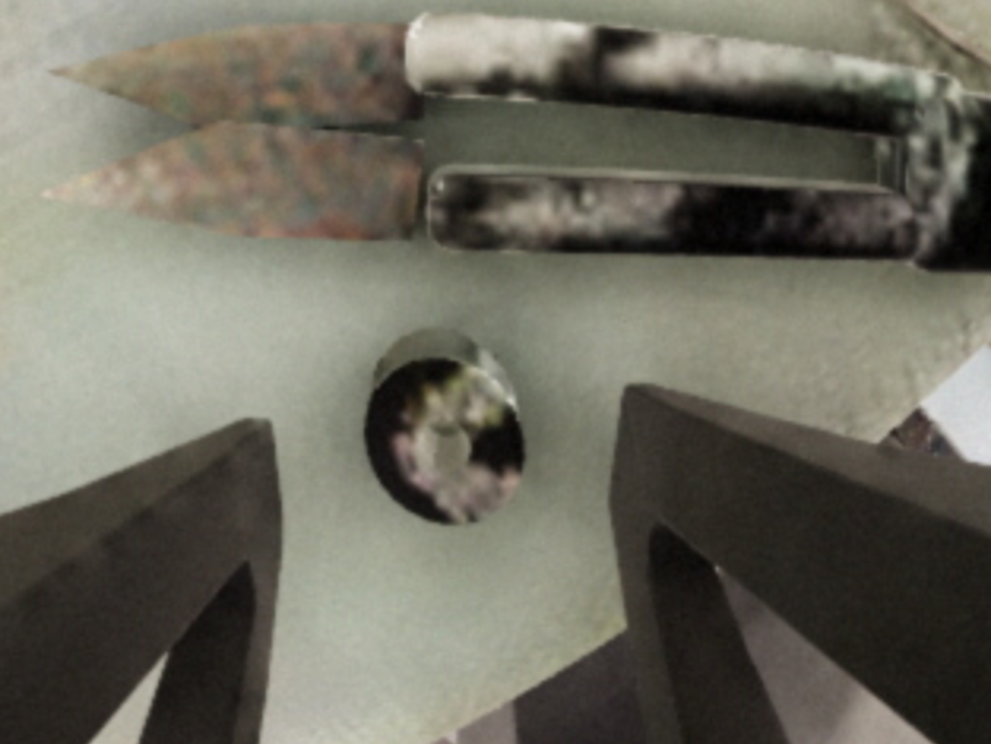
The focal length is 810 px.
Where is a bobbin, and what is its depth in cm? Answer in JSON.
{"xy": [422, 419], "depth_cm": 7.6}
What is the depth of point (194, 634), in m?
0.061
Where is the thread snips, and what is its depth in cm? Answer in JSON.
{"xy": [264, 182], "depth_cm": 7.3}
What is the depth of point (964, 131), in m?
0.066
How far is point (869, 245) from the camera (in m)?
0.070
